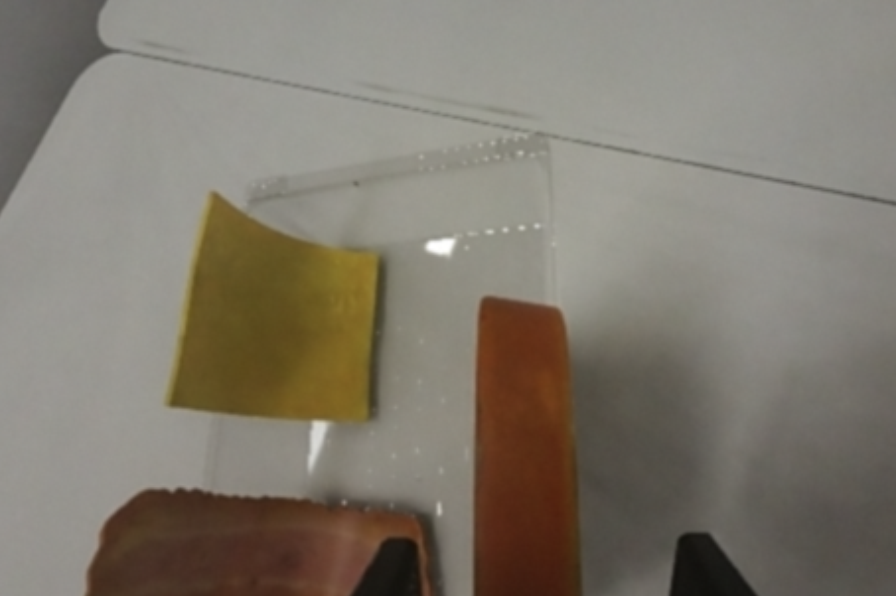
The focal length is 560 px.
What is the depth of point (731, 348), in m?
0.219
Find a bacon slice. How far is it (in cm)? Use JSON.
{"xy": [255, 545], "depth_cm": 21.6}
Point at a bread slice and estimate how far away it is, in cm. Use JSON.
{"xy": [522, 551], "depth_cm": 9.1}
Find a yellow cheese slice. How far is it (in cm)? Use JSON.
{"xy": [271, 350], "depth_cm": 23.4}
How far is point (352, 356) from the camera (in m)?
0.252
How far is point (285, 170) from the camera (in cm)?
30.6
